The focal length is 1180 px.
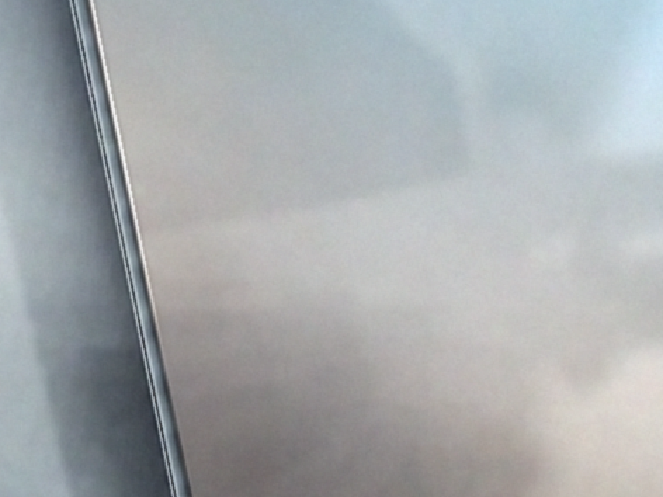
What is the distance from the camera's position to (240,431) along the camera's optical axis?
131mm

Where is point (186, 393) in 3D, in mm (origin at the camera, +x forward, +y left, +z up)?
(128, 16, -16)

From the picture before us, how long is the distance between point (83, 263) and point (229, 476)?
3.4 centimetres

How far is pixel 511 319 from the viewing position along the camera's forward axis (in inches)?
5.36

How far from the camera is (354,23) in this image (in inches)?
4.93

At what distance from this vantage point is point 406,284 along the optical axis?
0.132m

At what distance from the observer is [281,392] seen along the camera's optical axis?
13.1cm

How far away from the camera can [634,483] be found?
0.145 meters

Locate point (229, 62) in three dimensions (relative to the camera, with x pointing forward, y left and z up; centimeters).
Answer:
(12.3, 1.0, 1.9)

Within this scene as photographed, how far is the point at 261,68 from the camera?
0.406ft

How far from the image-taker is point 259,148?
12.5 cm

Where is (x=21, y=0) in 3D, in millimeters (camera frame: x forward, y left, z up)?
(140, 35, 28)

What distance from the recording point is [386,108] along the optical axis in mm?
128
